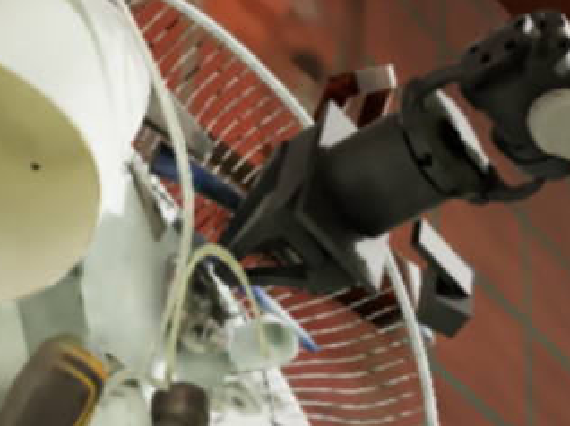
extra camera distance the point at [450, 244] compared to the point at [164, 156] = 1.9 m.
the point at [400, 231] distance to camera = 2.6 m.
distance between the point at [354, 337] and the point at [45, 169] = 1.6 m.
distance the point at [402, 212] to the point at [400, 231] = 1.9 m.
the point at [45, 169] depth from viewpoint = 0.7 m.
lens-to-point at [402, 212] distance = 0.7 m.
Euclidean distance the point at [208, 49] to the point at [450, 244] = 0.7 m.
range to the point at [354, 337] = 2.3 m.
